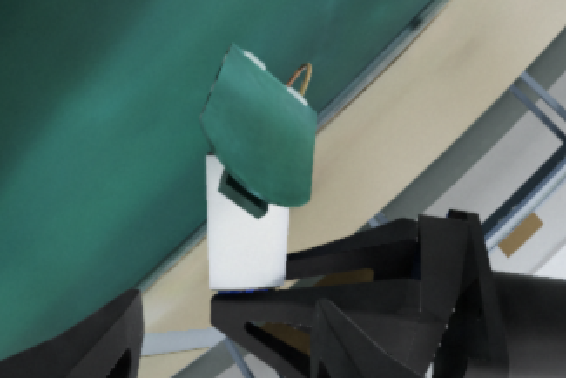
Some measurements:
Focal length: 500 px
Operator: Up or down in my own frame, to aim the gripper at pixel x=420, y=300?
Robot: down
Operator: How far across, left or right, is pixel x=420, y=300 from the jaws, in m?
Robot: right 0.059 m
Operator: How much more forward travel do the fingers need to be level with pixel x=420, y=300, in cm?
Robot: about 2.6 cm
